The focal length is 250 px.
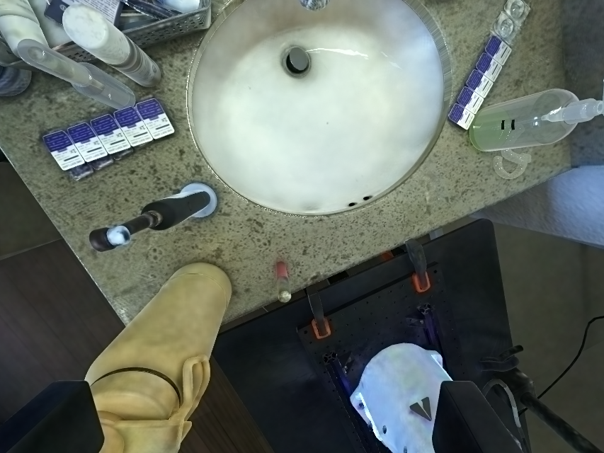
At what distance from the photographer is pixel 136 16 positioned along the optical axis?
1.089 feet

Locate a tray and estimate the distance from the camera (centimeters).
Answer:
(196, 24), 32.1 centimeters

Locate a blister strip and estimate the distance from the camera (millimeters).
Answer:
(110, 141), 348 millimeters

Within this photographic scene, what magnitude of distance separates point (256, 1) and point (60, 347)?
5.344 feet

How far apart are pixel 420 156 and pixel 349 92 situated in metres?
0.206

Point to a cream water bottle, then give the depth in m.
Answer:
(190, 313), 0.278 m

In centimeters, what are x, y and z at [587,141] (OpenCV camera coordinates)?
(53.9, -16.1, 41.7)

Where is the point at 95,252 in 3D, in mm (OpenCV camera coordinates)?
(-296, 37, 390)

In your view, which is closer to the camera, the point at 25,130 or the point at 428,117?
the point at 25,130

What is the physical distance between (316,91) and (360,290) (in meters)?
0.414

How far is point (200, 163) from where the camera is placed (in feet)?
1.244

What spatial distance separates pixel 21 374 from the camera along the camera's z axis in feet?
4.125

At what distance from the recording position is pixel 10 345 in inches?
48.18

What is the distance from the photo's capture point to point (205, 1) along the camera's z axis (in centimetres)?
31.1

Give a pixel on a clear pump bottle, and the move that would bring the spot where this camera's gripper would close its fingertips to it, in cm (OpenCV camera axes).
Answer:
[539,109], offset (32.4, -20.0, 22.4)

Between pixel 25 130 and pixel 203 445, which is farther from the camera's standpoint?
pixel 203 445

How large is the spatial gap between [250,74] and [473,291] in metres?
0.638

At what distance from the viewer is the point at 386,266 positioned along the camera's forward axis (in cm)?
46.2

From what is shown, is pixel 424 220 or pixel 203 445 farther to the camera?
pixel 203 445

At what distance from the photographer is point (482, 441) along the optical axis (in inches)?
1.68

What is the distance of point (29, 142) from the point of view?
0.352 meters
